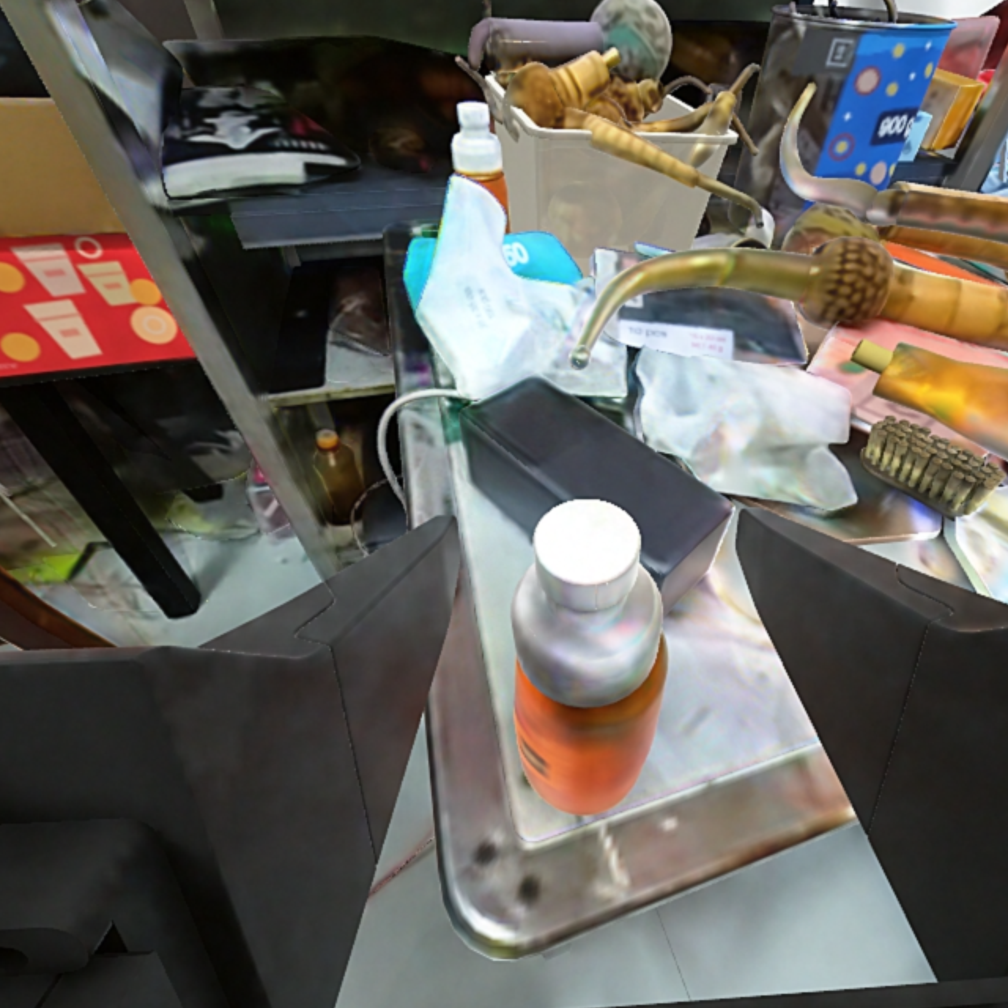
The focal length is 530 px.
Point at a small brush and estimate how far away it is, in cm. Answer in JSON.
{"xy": [906, 460], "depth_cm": 28.2}
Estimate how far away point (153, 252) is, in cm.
49.6
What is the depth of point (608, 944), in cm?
64.4
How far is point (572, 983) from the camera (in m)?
0.62
